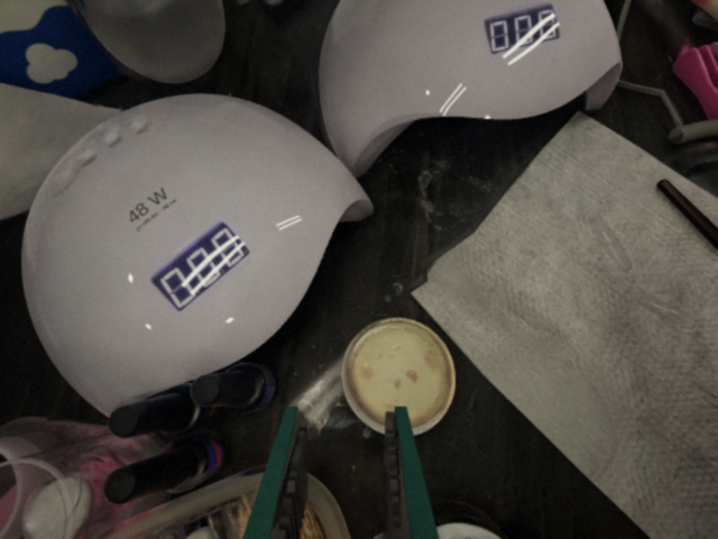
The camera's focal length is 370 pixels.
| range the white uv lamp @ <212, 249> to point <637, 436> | 24 cm |
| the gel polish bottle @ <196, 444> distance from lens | 18 cm |
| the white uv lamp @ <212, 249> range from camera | 15 cm |
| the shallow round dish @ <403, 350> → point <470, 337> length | 4 cm |
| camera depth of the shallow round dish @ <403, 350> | 22 cm |
